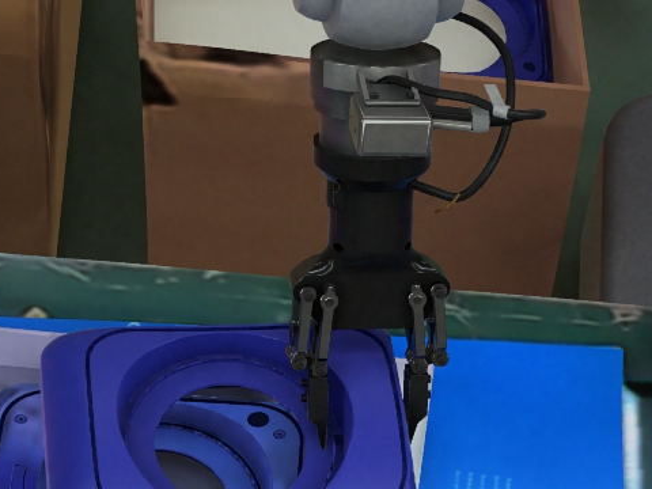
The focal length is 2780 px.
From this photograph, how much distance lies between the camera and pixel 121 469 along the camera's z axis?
1.597 m

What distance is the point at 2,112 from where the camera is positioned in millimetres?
2477

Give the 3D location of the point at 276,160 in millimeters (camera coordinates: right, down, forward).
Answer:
(-43, -72, 2396)

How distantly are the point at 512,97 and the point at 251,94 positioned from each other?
0.749m

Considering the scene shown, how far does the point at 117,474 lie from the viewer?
1594 millimetres

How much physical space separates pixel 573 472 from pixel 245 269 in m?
0.764

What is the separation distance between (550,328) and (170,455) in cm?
27.9

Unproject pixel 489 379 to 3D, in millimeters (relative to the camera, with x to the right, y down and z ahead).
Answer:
(109, 90, 1858)

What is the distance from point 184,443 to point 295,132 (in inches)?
24.62

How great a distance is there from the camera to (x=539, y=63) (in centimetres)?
241.7

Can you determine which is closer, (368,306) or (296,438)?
(368,306)

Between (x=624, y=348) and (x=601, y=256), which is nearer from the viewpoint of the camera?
(x=624, y=348)

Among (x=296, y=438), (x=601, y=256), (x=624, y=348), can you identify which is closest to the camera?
(x=296, y=438)

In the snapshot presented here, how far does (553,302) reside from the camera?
1896mm

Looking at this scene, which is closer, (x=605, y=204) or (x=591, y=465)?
(x=591, y=465)

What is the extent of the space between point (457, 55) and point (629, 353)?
0.647 meters

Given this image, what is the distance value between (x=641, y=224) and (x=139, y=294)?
0.762 m

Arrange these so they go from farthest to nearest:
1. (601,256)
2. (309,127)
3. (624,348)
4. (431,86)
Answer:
1. (601,256)
2. (309,127)
3. (624,348)
4. (431,86)

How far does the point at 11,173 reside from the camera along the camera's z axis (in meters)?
2.555

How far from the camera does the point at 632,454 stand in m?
1.834

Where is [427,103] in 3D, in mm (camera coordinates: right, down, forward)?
(58, -80, 1581)

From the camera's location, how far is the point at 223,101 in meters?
2.334

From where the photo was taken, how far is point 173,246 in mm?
2514
